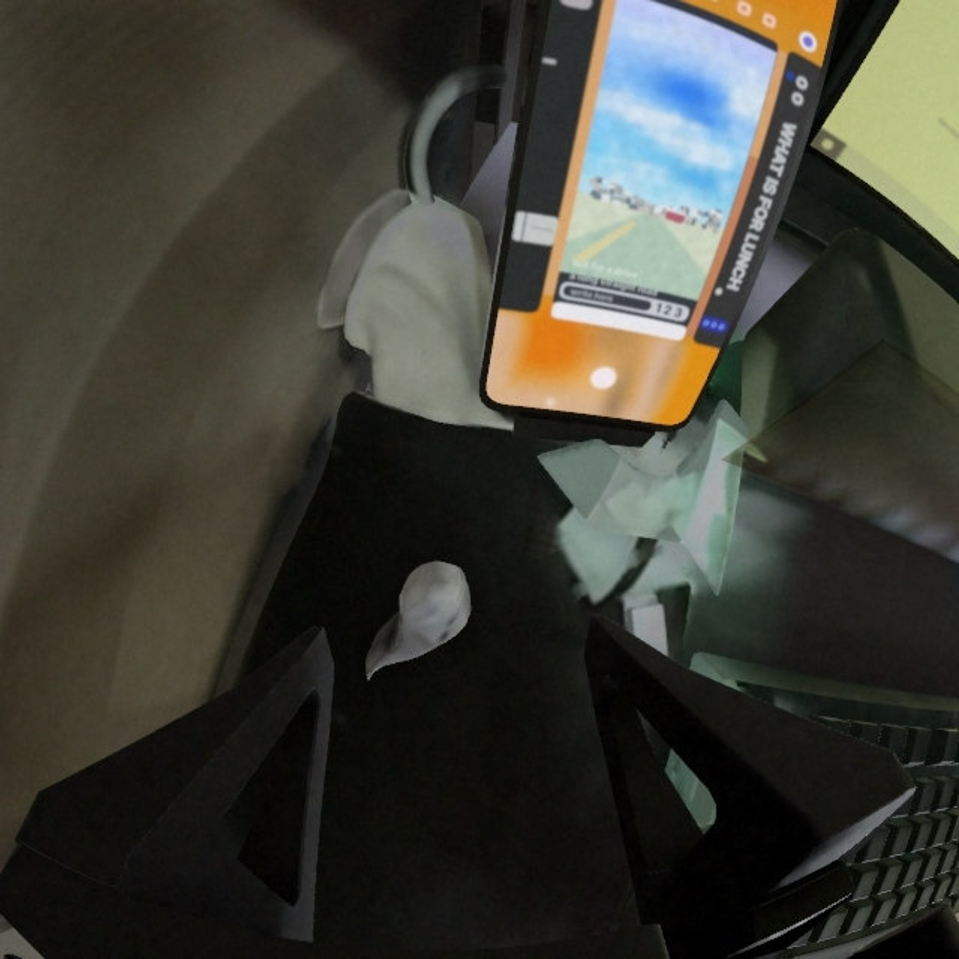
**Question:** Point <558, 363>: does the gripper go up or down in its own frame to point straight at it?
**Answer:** It's up.

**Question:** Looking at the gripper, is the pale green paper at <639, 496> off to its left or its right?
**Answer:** My answer: right.

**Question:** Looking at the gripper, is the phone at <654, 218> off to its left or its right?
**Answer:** My answer: right.

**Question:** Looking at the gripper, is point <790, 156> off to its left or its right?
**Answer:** My answer: right.

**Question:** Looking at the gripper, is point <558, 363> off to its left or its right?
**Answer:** My answer: right.

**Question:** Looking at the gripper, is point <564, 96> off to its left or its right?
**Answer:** My answer: right.

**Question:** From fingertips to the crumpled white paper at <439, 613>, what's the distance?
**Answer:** Around 0.021 m, I'd say.

